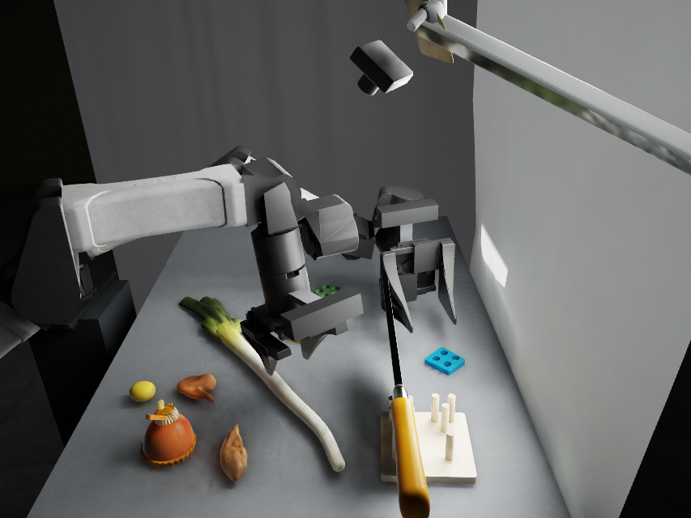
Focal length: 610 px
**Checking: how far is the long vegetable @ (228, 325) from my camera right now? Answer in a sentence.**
From the viewpoint of this photo, the long vegetable @ (228, 325) is 37.6 inches away.

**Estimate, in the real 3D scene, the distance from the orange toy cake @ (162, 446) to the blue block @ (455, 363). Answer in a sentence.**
From the orange toy cake @ (162, 446) to the blue block @ (455, 363) it is 16.2 inches.

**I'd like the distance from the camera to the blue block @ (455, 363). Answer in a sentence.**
The blue block @ (455, 363) has a depth from the camera of 34.5 inches.

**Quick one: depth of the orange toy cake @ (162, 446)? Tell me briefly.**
The orange toy cake @ (162, 446) sits 28.5 inches from the camera.

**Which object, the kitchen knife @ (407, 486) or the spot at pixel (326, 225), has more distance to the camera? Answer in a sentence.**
For the kitchen knife @ (407, 486) versus the spot at pixel (326, 225), the deeper object is the spot at pixel (326, 225).

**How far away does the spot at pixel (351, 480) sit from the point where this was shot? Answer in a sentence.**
The camera sees the spot at pixel (351, 480) at a depth of 27.6 inches.

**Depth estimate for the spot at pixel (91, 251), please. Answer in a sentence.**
The spot at pixel (91, 251) is at a depth of 40.6 inches.

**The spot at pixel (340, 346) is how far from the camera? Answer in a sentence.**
Relative to the camera, the spot at pixel (340, 346) sits at a depth of 37.0 inches.

